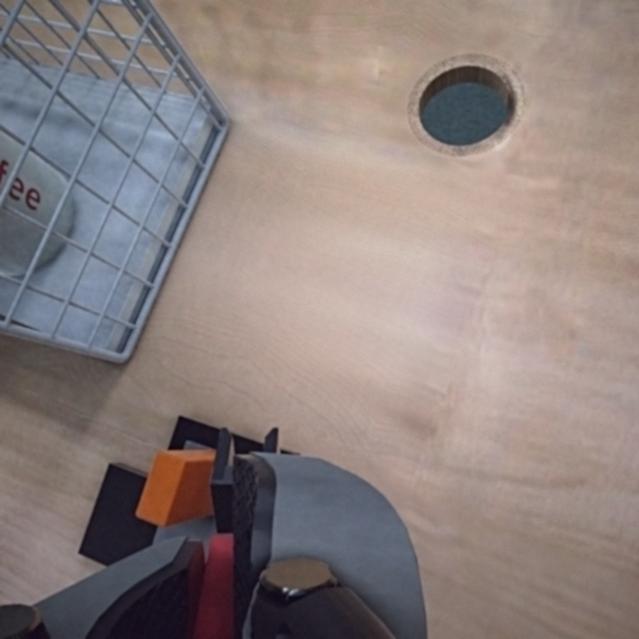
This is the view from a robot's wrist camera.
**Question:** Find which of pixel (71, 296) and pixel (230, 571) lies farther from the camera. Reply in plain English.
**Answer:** Pixel (71, 296), by depth.

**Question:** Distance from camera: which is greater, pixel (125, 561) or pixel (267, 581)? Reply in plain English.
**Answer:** Pixel (125, 561) is further.

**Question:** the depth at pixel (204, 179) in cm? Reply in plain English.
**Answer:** Depth: 31 cm.

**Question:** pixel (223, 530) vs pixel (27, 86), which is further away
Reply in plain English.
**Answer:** Pixel (27, 86) is the farther one.

